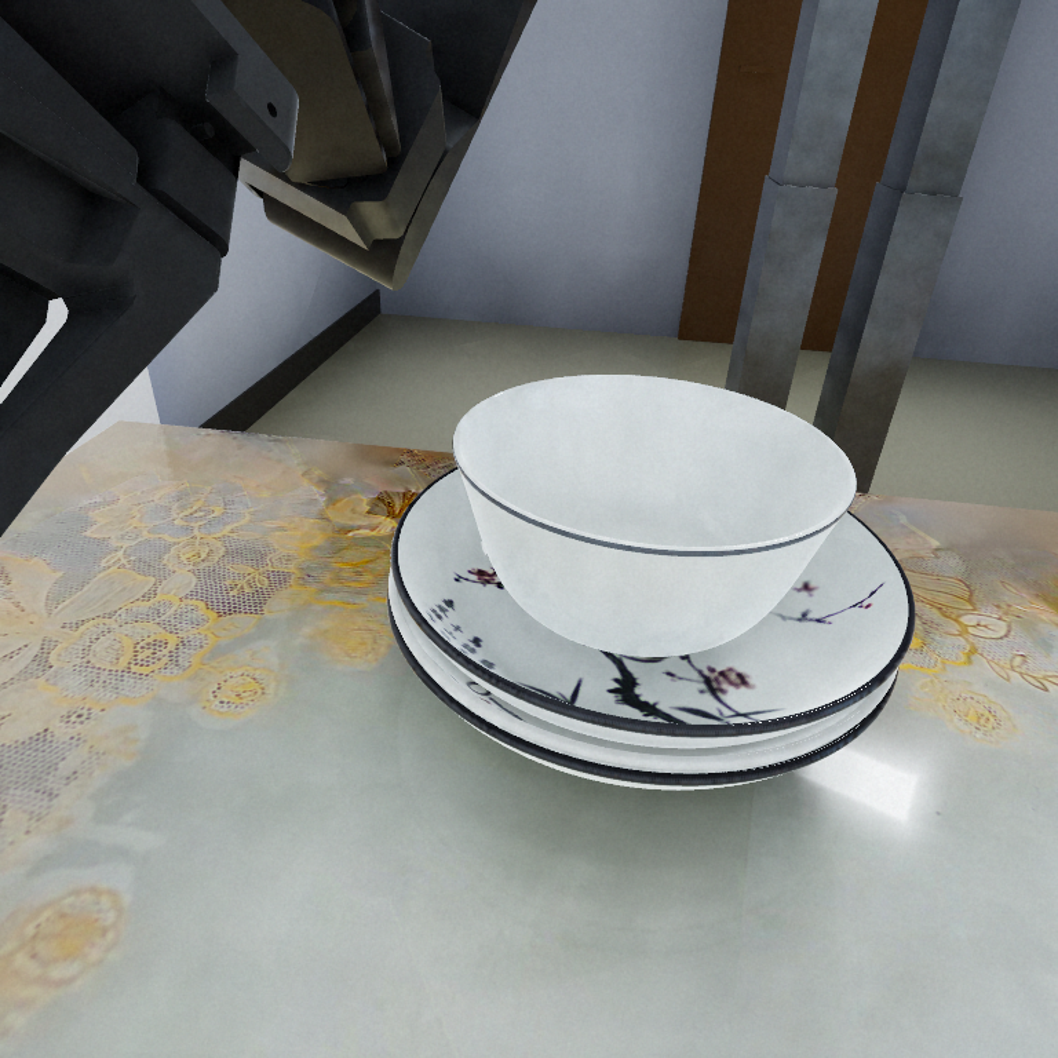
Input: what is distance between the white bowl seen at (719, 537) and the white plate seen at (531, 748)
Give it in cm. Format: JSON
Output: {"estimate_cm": 13.0}
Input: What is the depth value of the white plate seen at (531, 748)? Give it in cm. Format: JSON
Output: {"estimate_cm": 20.5}
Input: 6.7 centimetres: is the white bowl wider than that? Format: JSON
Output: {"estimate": true}
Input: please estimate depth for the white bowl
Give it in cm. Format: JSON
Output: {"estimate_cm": 29.4}
